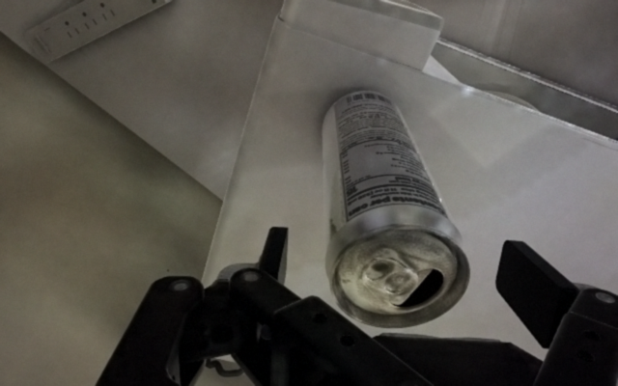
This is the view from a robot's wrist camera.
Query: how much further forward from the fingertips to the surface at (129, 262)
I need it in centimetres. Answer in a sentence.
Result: The along-axis distance from the fingertips to the surface at (129, 262) works out to 29.1 centimetres.
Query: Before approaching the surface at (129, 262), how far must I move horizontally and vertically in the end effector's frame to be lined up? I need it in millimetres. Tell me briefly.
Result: Move the gripper 271 millimetres left and 172 millimetres down.
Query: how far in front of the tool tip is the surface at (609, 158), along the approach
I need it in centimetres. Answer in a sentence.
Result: The forward distance from the fingertips along the tool axis to the surface at (609, 158) is 13.8 centimetres.
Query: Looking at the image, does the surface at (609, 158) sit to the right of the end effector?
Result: Yep.
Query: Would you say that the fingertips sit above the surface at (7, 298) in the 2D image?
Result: Yep.
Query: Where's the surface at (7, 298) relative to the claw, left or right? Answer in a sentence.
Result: In the photo, the surface at (7, 298) is found to the left of the gripper.
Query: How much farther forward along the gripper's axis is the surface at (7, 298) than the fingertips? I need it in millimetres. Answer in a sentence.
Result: Moving straight along its axis, the tool tip reaches the level of the surface at (7, 298) after 167 millimetres.
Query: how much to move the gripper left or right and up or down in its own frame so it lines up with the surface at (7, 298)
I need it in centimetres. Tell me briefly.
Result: It's 32.9 centimetres left and 14.4 centimetres down.
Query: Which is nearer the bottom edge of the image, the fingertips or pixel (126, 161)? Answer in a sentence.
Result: The fingertips are closer to the bottom edge than pixel (126, 161).
